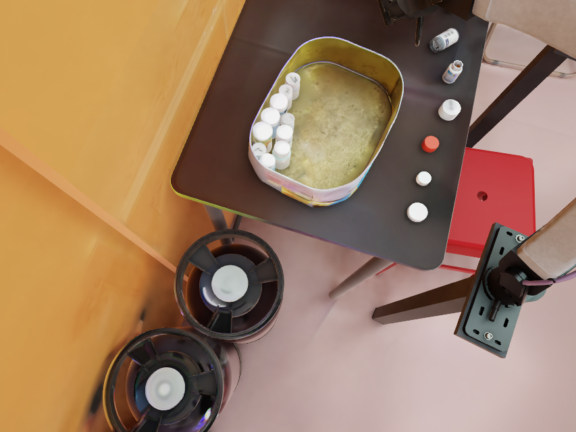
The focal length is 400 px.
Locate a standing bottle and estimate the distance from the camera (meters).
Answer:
[264,128], 0.684 meters

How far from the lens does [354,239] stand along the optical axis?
2.299 feet

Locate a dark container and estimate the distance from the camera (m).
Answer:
(175, 374), 0.773 m

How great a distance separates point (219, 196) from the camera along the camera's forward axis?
0.712 m

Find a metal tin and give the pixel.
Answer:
(367, 100)

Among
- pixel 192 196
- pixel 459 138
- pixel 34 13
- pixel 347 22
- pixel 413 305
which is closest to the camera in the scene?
pixel 34 13

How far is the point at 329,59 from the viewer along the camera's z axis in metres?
0.798

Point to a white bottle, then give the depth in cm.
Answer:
[448,37], 80.7 cm

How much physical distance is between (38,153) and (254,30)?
579 mm

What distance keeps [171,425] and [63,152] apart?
62.1 centimetres

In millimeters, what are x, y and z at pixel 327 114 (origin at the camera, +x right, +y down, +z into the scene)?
(74, -194, 769)

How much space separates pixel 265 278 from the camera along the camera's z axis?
853 millimetres

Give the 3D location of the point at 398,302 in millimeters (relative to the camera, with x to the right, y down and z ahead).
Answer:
(313, 246, 1160)

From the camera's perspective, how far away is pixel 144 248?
0.794 m

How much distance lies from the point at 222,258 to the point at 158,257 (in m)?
0.142

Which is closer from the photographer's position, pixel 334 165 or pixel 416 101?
pixel 334 165

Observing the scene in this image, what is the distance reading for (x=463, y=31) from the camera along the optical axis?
0.849 metres

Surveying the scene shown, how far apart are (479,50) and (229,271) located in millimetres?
688

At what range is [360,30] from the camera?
0.838 meters

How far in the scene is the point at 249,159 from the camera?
736 mm

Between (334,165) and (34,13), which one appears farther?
(334,165)
